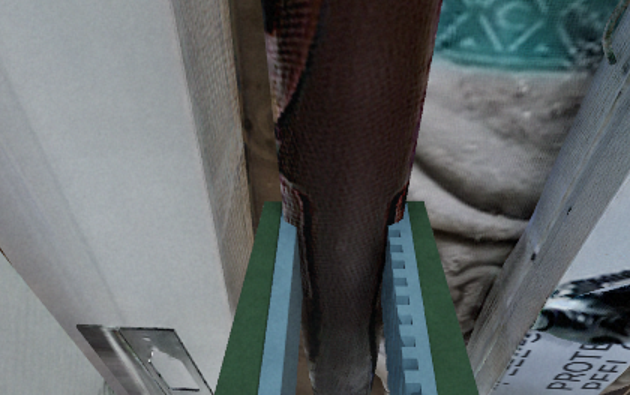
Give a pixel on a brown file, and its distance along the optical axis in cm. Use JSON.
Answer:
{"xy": [330, 132], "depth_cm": 8.3}

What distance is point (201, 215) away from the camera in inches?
6.93

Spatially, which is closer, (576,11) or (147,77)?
(147,77)

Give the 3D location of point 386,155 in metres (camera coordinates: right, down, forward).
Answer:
(0.011, -0.006, 0.088)

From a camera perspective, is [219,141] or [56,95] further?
[219,141]

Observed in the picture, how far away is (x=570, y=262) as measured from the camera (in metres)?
0.174

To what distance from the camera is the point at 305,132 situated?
3.34 inches

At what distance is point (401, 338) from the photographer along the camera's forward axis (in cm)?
8.2

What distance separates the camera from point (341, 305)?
0.387 feet

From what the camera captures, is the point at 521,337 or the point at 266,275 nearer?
the point at 266,275

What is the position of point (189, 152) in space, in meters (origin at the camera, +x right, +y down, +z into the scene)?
(-0.033, -0.012, 0.156)

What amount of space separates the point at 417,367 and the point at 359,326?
0.048m

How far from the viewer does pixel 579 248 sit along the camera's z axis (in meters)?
0.169

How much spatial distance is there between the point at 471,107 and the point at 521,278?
3.26 inches

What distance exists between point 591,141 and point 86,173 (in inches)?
5.91

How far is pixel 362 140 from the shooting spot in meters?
0.084

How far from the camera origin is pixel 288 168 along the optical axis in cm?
9.3
